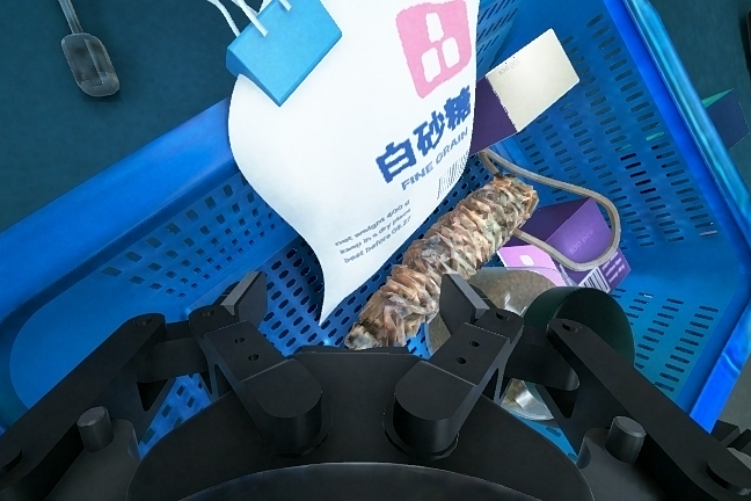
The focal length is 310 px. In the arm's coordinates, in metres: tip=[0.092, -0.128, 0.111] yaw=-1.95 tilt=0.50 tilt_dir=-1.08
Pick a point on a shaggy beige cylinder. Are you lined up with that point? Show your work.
Shaggy beige cylinder: pixel (440, 251)
Going straight down, the gripper lands at: (344, 284)
Error right in the image ≈ 0.064 m
Error up in the image ≈ 0.020 m
Image right, in the arm's axes = (cos(yaw), sin(yaw)) = (cos(-1.95), sin(-1.95)) = (-0.370, -0.929)
Image up, in the arm's axes = (-sin(yaw), cos(yaw)) = (0.929, -0.370)
Move = error right · image right + error up · image up = 0.064 · (-0.370, -0.929) + 0.020 · (0.929, -0.370) = (-0.005, -0.067) m
Target = tip + move = (0.092, -0.128) + (-0.005, -0.067) = (0.087, -0.195) m
Distance to move = √((-0.005)² + (-0.067)²) = 0.067 m
Lined up (within 0.02 m)? 0.067 ≥ 0.02, so no
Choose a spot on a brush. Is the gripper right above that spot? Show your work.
Brush: pixel (93, 52)
Going straight down, the gripper lands at: (344, 284)
Error right in the image ≈ -0.133 m
Error up in the image ≈ 0.120 m
Image right, in the arm's axes = (cos(yaw), sin(yaw)) = (cos(-1.95), sin(-1.95)) = (-0.370, -0.929)
Image up, in the arm's axes = (-sin(yaw), cos(yaw)) = (0.929, -0.370)
Move = error right · image right + error up · image up = -0.133 · (-0.370, -0.929) + 0.120 · (0.929, -0.370) = (0.161, 0.079) m
Target = tip + move = (0.092, -0.128) + (0.161, 0.079) = (0.253, -0.049) m
Distance to move = √(0.161² + 0.079²) = 0.179 m
Lined up (within 0.02 m)? 0.179 ≥ 0.02, so no
